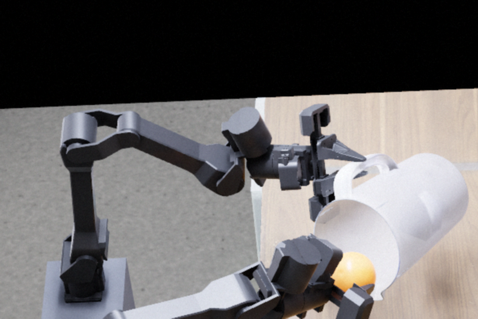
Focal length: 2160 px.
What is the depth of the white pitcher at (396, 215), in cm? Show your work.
Physical size ≈ 20.1 cm
Edge pixels: (344, 165), (430, 248)
Apparent size = √((430 - 344)² + (248 - 165)²) = 120 px
Distance = focal length × physical size / apparent size = 2160 × 20.1 / 120 = 361.8 cm
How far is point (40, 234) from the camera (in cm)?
503.4
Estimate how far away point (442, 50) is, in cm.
178.2
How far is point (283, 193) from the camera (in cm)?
387.6
